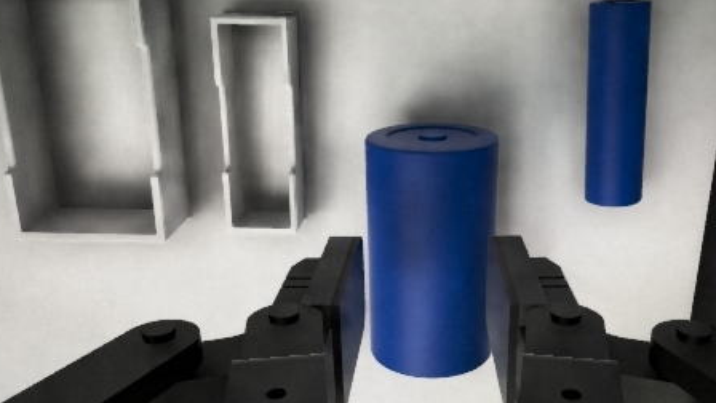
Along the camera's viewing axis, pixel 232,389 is 4 inches out.
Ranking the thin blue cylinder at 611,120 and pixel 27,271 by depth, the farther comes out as pixel 27,271.
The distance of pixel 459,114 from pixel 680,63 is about 2 inches.
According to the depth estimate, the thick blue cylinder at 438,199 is 7 inches from the camera.
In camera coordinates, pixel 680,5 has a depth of 7 inches.
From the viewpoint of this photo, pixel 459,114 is 8 inches away.
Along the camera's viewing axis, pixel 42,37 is 8 inches out.
